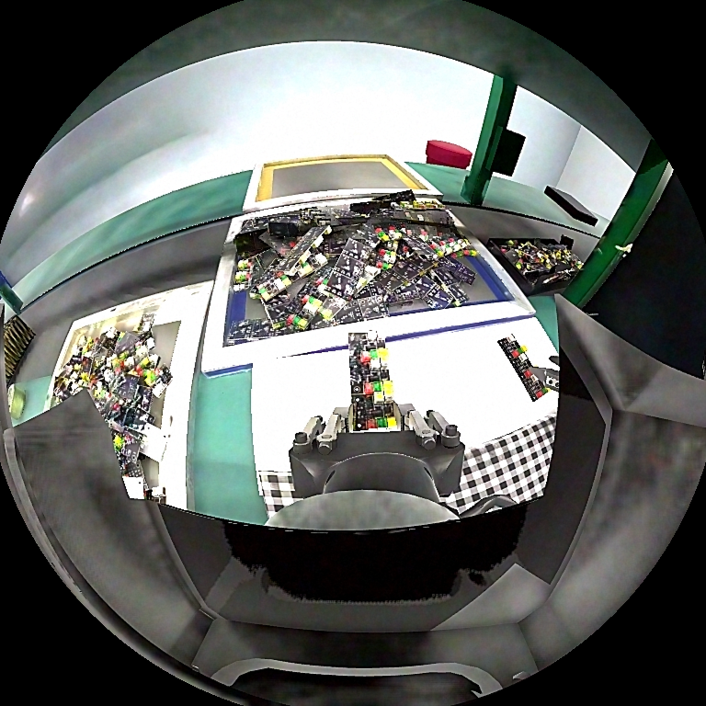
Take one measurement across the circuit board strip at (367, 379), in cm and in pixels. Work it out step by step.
True span ≈ 3.9 cm
Edges: (350, 381), (389, 378)
Apparent span = sqrt((389 - 350)^2 + (381 - 378)^2) = 39 px
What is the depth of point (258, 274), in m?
0.407
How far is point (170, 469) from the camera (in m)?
0.215
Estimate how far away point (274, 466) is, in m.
0.242
